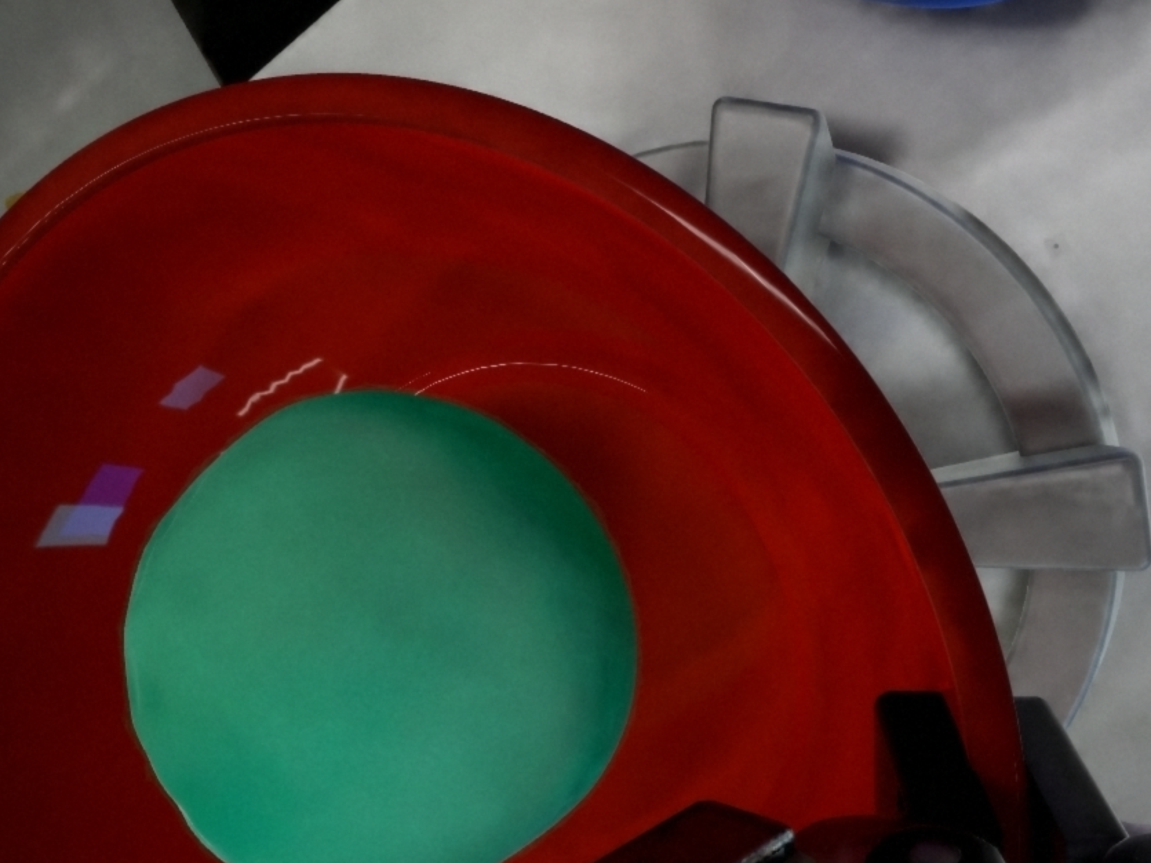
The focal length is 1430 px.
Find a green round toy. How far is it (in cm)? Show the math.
Pixel: (383, 541)
Edges: (176, 815), (574, 480)
Apparent size = √((574 − 176)² + (815 − 480)²) = 520 px
Physical size ≈ 6.2 cm
Depth = focal length × physical size / apparent size = 1430 × 6.2 / 520 = 17.1 cm
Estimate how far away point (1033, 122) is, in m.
0.230
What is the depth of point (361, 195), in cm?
18.0
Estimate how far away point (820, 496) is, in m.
0.184
